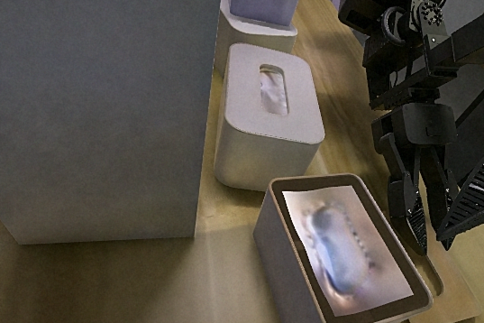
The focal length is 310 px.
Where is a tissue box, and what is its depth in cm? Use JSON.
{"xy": [333, 246], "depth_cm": 26.8}
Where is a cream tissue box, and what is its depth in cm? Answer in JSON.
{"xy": [246, 166], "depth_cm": 34.6}
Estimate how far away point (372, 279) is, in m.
0.255
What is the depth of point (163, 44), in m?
0.160
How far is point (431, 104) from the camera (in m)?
0.365
